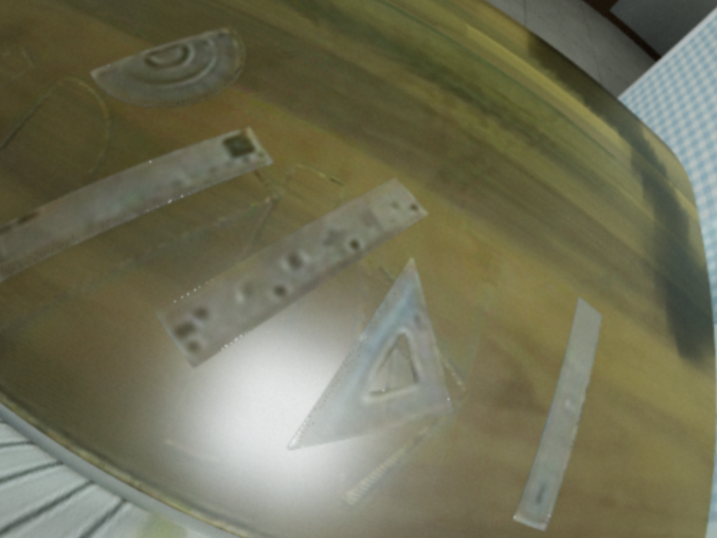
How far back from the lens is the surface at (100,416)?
~15.5 centimeters.

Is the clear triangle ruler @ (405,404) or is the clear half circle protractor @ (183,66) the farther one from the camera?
The clear half circle protractor.

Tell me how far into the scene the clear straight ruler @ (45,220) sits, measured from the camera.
~17.2 centimeters.

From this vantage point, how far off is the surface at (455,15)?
~38.3 centimeters.

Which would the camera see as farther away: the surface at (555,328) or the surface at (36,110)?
The surface at (555,328).

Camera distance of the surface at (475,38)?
~37.6 centimeters.

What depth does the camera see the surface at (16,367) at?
~14.7 centimeters.

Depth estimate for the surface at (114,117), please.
~20.9 centimeters.

